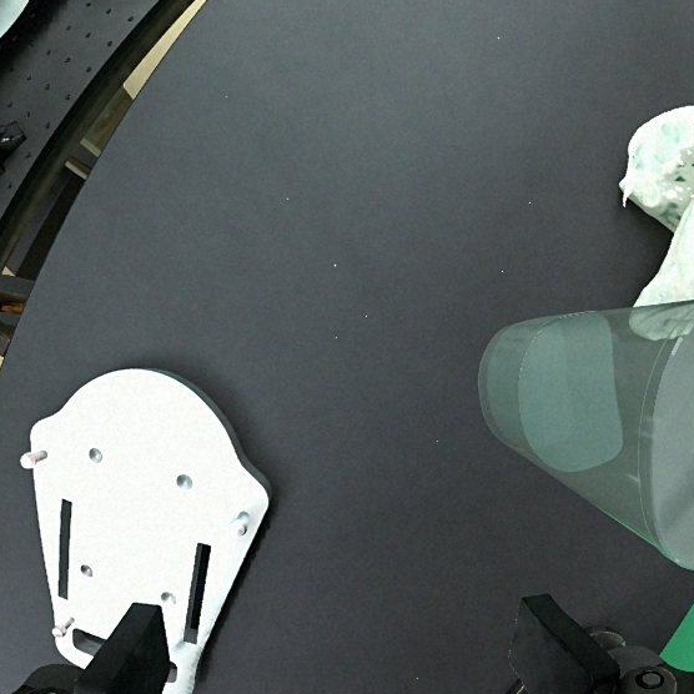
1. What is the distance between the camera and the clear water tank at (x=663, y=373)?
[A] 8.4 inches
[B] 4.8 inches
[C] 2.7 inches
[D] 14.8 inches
[B]
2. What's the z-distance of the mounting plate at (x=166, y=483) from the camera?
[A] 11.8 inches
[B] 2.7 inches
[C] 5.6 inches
[A]
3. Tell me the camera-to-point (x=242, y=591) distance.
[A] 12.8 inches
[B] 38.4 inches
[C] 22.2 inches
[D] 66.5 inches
[A]
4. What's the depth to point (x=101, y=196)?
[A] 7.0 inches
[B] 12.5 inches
[B]
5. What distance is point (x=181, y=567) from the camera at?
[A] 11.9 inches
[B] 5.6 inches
[A]
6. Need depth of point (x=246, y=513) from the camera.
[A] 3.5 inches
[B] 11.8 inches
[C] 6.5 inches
[B]
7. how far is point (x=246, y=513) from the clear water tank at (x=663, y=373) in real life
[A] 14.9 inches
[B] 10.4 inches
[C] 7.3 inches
[B]
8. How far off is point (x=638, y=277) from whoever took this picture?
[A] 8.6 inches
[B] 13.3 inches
[B]
